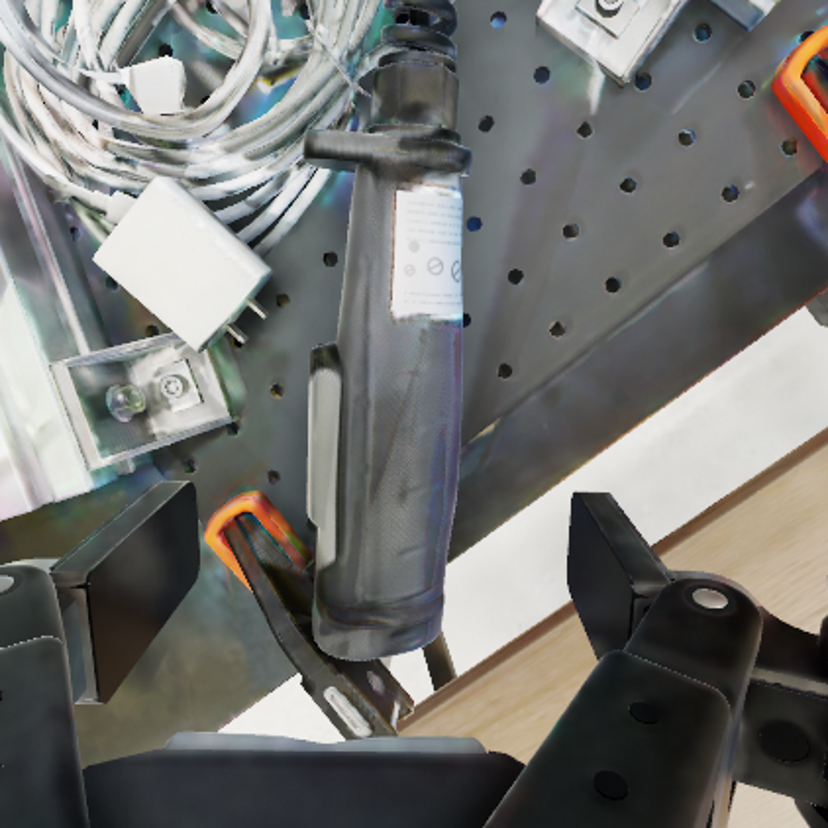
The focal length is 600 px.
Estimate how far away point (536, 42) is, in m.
0.215
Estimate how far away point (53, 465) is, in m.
0.207
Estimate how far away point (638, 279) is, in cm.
22.1
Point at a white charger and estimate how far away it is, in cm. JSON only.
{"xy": [199, 307], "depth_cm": 20.8}
